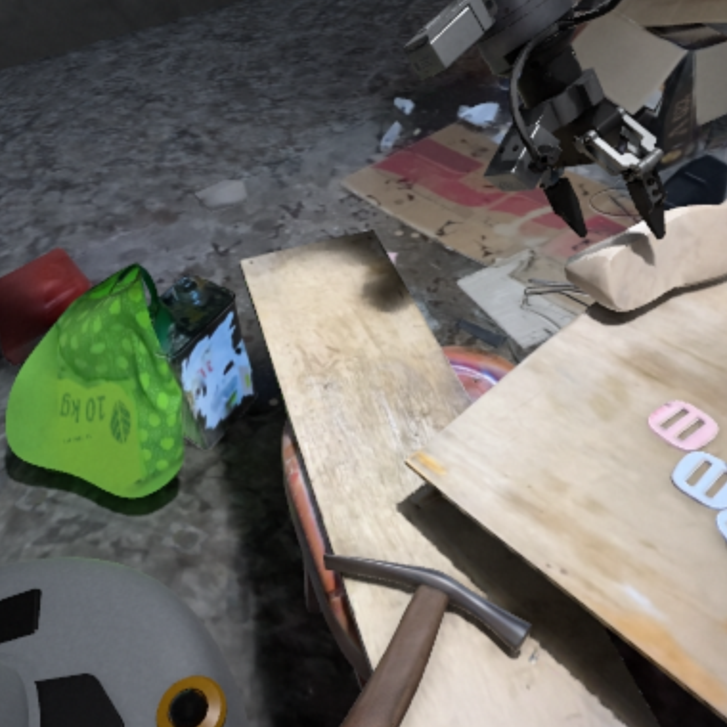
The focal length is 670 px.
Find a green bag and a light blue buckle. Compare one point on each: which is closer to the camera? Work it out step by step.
Green bag: pixel (69, 402), depth ≈ 115.3 cm
Light blue buckle: pixel (682, 473), depth ≈ 47.5 cm
Compare the depths: 47.5 < 115.3
Answer: light blue buckle
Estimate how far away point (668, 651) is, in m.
0.399
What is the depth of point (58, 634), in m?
0.748
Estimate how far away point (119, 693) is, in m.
0.697
